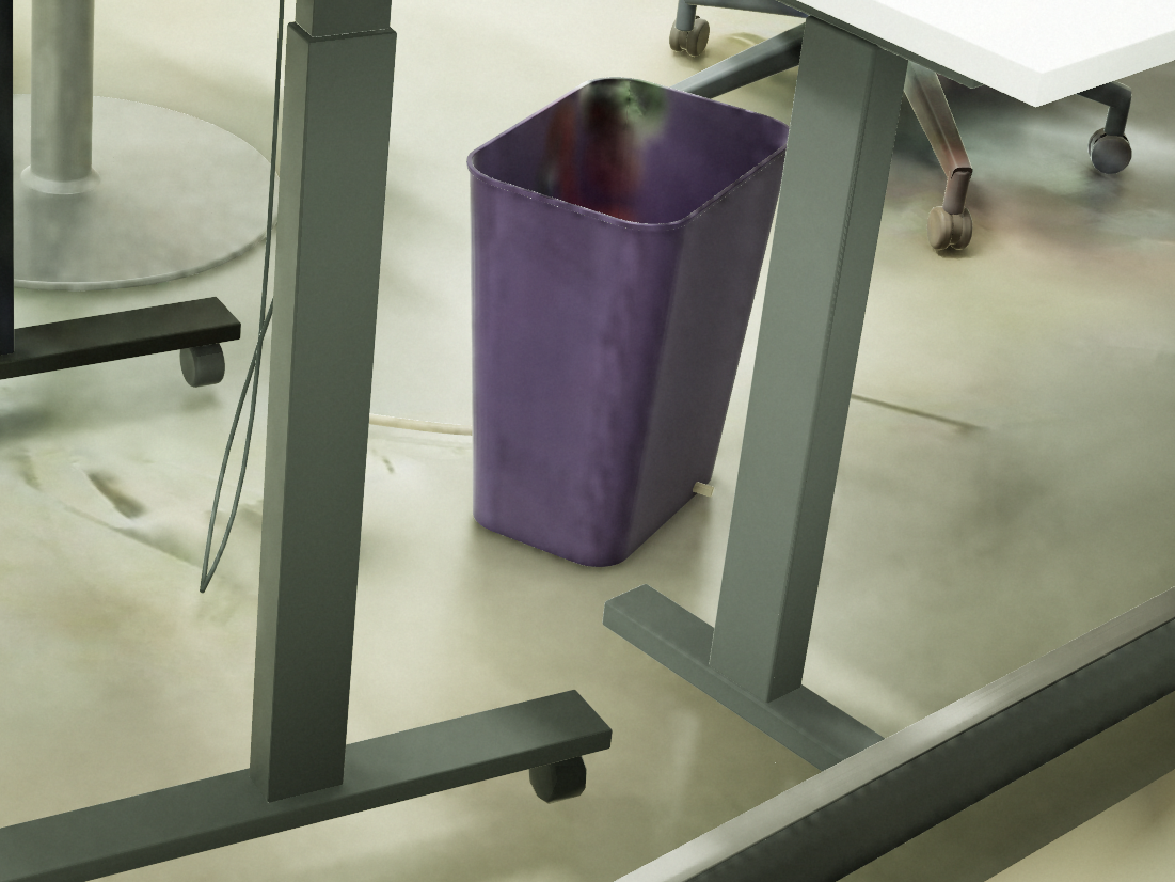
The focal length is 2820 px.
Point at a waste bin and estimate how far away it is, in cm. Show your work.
Location: (588, 184)
Edge pixels: (534, 547), (645, 81)
Apparent size = sqrt((645 - 534)^2 + (547 - 81)^2) = 479 px
True size: about 51.0 cm
Depth = focal length * true size / apparent size = 2820 * 51.0 / 479 = 300.3 cm
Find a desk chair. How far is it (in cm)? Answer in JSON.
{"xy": [948, 226], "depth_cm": 358.5}
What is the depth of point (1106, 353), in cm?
341.3
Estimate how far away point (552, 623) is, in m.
2.81
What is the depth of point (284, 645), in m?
2.28
